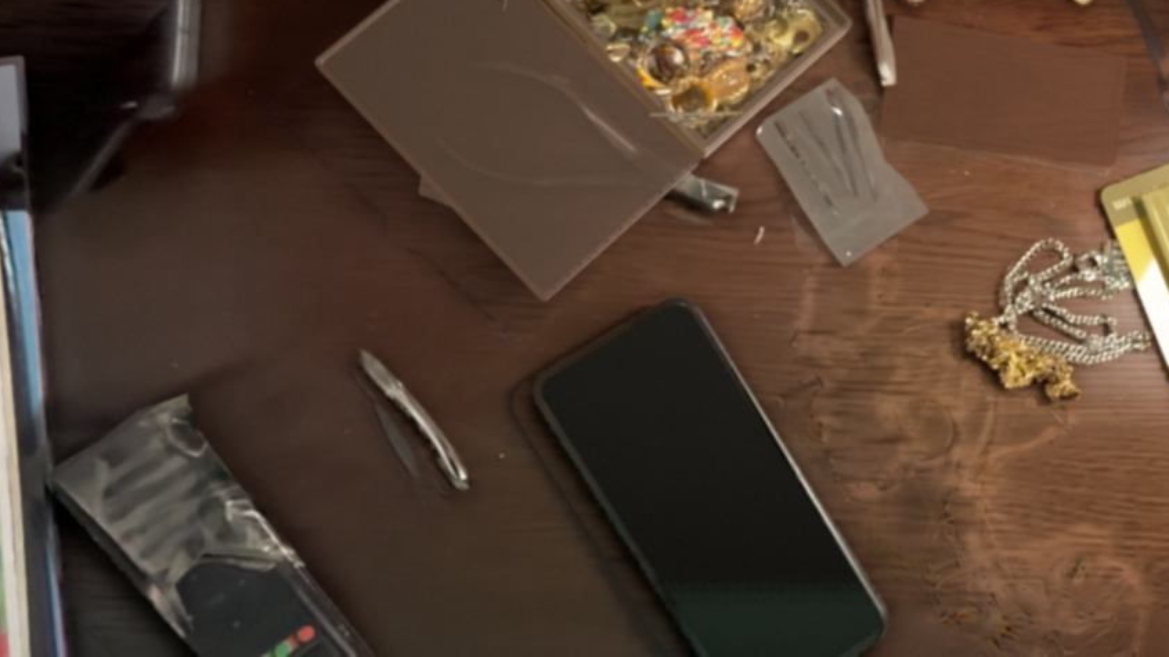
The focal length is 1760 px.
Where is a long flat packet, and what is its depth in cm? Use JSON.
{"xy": [184, 544], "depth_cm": 71.0}
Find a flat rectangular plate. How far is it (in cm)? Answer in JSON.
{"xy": [930, 104], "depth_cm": 79.4}
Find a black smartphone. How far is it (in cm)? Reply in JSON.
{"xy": [768, 578], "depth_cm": 74.3}
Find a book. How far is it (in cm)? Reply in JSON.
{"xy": [24, 631], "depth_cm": 67.4}
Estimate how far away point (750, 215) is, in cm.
78.0
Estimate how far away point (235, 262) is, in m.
0.752
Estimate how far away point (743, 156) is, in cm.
78.4
